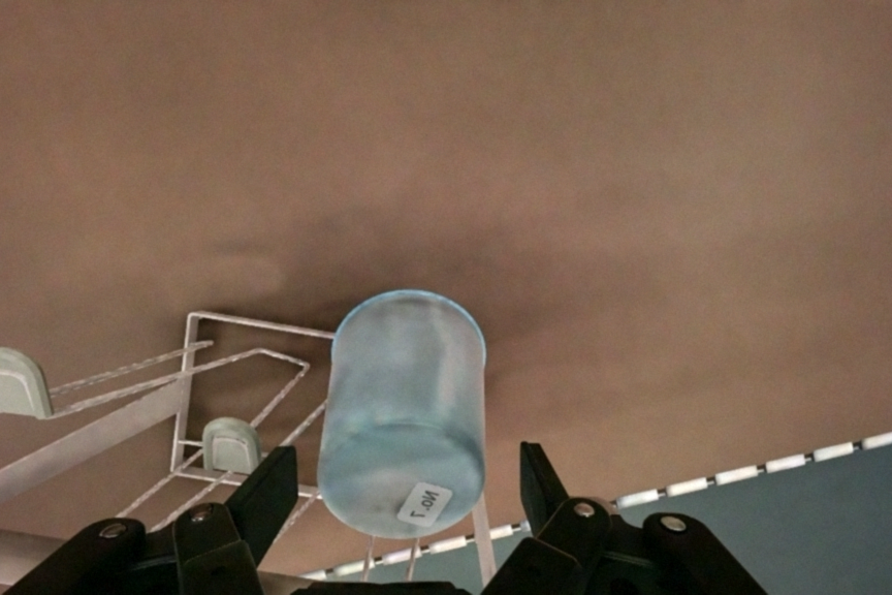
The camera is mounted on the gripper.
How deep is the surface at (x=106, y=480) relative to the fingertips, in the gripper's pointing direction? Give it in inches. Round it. I'd say 6 inches.
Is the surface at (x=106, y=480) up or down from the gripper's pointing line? You'd move down.
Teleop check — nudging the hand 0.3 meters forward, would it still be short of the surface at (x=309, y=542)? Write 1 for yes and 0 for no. 0
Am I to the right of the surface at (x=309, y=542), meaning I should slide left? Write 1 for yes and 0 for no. 1
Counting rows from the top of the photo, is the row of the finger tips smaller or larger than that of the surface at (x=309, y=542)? The row number is smaller for the finger tips.
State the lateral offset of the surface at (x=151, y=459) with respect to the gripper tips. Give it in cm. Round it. For the surface at (x=151, y=459): 22 centimeters left.
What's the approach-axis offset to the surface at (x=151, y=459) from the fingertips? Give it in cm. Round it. Roughly 15 centimeters ahead of the tips.
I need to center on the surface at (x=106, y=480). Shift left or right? Left.
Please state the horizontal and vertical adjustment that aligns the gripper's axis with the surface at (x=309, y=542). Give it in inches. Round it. Move 4 inches left and 6 inches down.
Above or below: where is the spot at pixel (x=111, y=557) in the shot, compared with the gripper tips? In the shot, the spot at pixel (x=111, y=557) is below the gripper tips.
